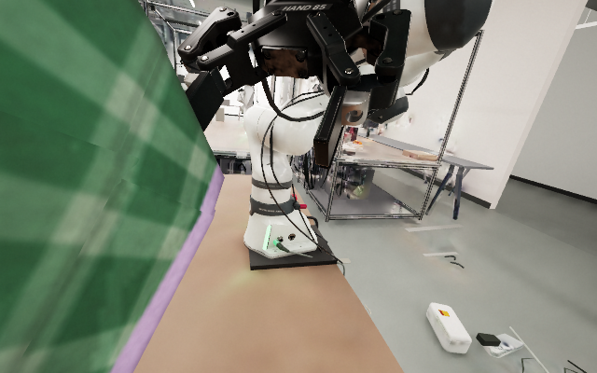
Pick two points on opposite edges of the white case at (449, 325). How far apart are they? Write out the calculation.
True size ≈ 15.4 cm
Edge pixels: (436, 335), (459, 320)
Apparent size = sqrt((459 - 436)^2 + (335 - 320)^2) = 27 px
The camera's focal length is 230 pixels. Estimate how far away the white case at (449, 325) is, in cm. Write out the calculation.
Distance = focal length * true size / apparent size = 230 * 15.4 / 27 = 131.2 cm
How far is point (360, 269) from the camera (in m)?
1.793
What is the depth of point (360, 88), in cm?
12.4
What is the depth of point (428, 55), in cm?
40.1
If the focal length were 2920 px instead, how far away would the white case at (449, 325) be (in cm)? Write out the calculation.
Distance = focal length * true size / apparent size = 2920 * 15.4 / 27 = 1665.5 cm
